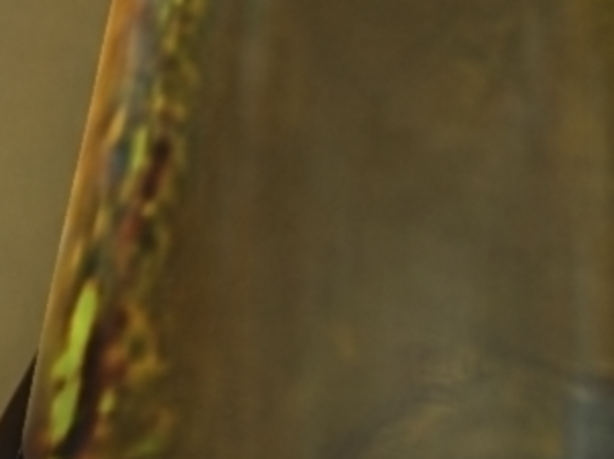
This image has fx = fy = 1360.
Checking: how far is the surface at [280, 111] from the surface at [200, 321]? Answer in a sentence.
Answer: The surface at [280, 111] and the surface at [200, 321] are 0.9 inches apart.
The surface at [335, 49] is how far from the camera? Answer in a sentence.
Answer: The surface at [335, 49] lies at roughly 5.3 inches from the camera.
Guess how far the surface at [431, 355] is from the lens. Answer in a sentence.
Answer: The estimated depth of the surface at [431, 355] from the camera is 4.6 inches.
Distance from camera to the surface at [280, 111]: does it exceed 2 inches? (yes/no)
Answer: Yes
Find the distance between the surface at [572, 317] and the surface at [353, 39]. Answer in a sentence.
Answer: The distance from the surface at [572, 317] to the surface at [353, 39] is 1.4 inches.
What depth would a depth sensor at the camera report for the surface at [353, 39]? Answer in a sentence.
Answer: The surface at [353, 39] lies at roughly 5.4 inches from the camera.
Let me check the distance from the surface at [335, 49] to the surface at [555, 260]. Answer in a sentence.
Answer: Between the surface at [335, 49] and the surface at [555, 260], the distance is 1.2 inches.
